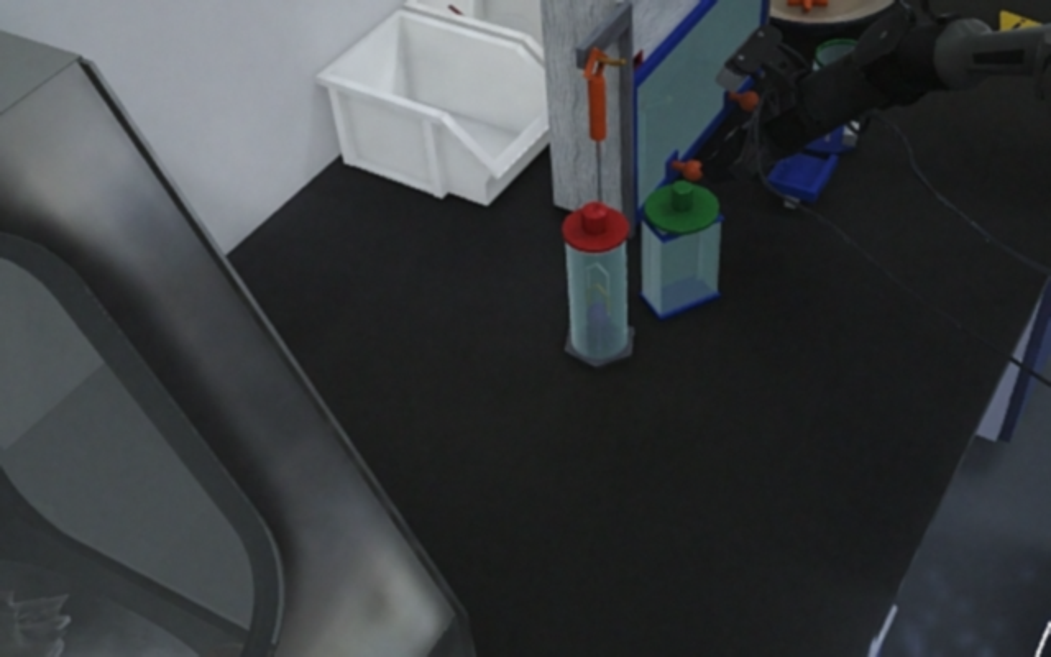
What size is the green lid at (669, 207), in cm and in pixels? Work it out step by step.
Real span: about 6.8 cm
Opposite edges: (643, 207), (718, 207)
Span in the image = 718 - 643 = 75 px
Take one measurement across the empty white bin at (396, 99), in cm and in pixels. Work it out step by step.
Real span: about 18.6 cm
Opposite edges: (410, 185), (457, 26)
Span in the image = sqrt((457 - 410)^2 + (185 - 26)^2) = 166 px
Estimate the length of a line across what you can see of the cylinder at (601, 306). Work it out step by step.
Real span: about 5.1 cm
Opposite edges: (570, 306), (626, 306)
Span in the image = 626 - 570 = 56 px
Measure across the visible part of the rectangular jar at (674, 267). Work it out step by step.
Real span: about 7.3 cm
Opposite edges: (642, 267), (718, 267)
Span in the image = 718 - 642 = 76 px
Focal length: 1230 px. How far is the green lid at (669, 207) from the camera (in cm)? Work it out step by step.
Distance = focal length * real span / span in the image = 1230 * 6.8 / 75 = 111.5 cm
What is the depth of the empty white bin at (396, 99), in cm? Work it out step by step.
Distance = focal length * real span / span in the image = 1230 * 18.6 / 166 = 137.8 cm
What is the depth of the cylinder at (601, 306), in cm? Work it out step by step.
Distance = focal length * real span / span in the image = 1230 * 5.1 / 56 = 112.0 cm
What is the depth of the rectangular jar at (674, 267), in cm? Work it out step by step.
Distance = focal length * real span / span in the image = 1230 * 7.3 / 76 = 118.1 cm
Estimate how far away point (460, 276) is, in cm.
125.2
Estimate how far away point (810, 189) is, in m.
1.261
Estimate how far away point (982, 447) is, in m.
1.990
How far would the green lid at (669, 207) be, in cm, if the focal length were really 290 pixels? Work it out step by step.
Distance = focal length * real span / span in the image = 290 * 6.8 / 75 = 26.3 cm
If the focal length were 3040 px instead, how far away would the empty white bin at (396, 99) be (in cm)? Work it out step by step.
Distance = focal length * real span / span in the image = 3040 * 18.6 / 166 = 340.6 cm
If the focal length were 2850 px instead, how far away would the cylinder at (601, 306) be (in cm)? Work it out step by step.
Distance = focal length * real span / span in the image = 2850 * 5.1 / 56 = 259.6 cm
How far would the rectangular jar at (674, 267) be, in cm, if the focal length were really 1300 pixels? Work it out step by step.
Distance = focal length * real span / span in the image = 1300 * 7.3 / 76 = 124.9 cm
